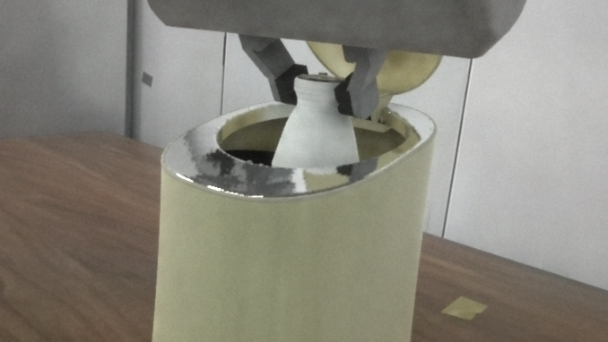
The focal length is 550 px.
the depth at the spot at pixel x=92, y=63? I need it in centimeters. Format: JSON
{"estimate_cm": 93.0}
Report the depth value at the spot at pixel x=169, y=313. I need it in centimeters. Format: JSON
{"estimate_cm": 27.3}
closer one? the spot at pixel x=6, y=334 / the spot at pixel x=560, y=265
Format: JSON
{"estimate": "spot at pixel x=6, y=334"}
